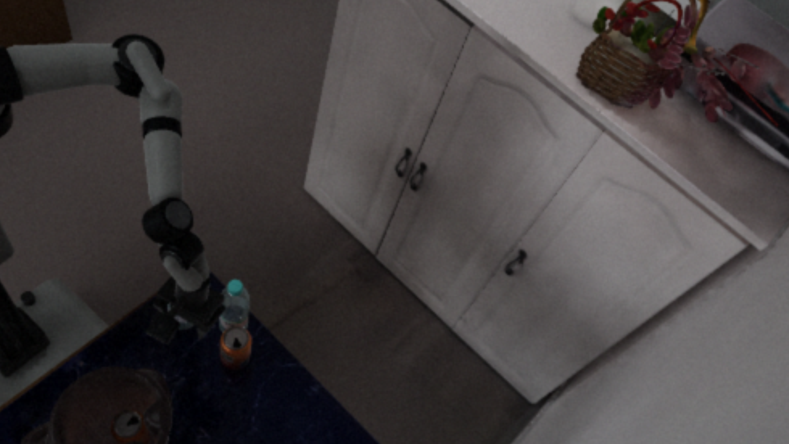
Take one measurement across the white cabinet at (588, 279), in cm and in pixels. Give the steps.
True size ≈ 38.7 cm
Edge pixels: (528, 231), (643, 323)
Size in pixels = √((643 − 528)² + (323 − 231)²) = 147 px
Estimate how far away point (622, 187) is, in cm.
163.7
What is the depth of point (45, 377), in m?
1.50
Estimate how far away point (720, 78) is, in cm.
154.1
